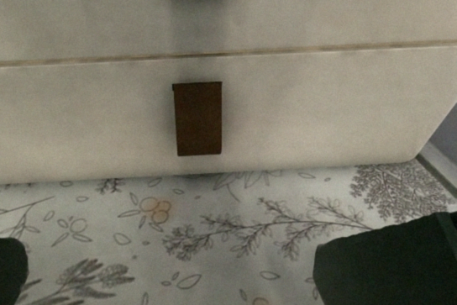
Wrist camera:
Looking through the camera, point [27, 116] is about 147 mm away.
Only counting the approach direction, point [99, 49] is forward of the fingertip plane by 49 mm.
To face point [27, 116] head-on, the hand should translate 69 mm to the left and 20 mm up.
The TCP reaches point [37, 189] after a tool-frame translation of 80 mm to the left, 27 mm down and 82 mm forward.
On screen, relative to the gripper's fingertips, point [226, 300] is lower.
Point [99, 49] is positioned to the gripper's left.
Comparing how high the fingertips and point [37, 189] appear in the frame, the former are lower.
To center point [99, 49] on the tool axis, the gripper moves 30 mm to the left and 50 mm up.
